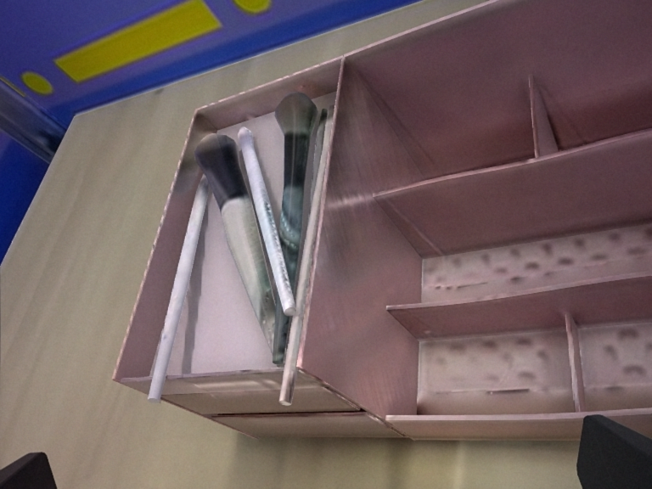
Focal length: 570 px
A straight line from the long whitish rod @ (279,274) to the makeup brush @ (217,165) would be 4 inches long.
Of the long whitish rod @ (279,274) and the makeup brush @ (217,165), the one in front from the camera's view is the long whitish rod.
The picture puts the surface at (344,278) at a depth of 10 inches.
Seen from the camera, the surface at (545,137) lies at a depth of 11 inches.
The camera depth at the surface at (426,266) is 13 inches.
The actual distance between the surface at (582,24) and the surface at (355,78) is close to 4 inches.
